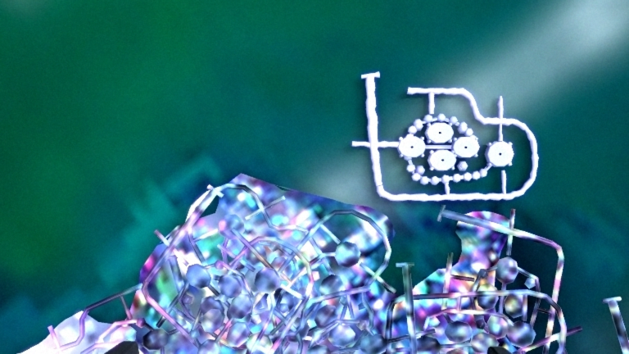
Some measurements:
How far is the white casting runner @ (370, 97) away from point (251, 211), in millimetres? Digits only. 50
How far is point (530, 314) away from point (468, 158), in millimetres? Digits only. 53
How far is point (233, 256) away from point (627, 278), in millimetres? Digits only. 122
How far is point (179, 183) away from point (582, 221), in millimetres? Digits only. 126
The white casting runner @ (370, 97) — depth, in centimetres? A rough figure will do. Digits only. 15
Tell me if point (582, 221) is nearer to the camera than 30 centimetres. Yes
